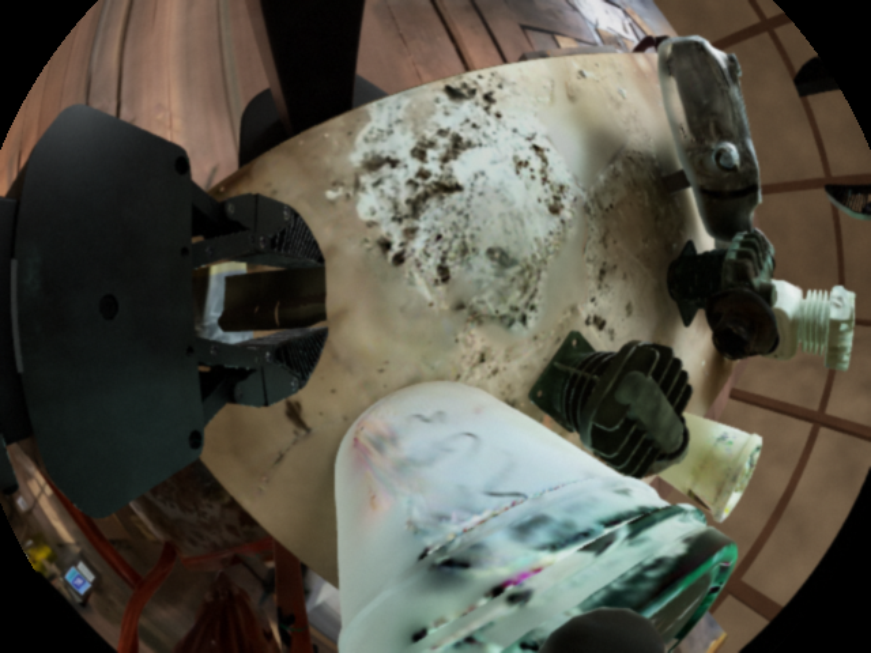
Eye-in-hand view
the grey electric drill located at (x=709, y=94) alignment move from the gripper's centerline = Right by 347 mm, up by 212 mm
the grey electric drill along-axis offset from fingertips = 40 mm
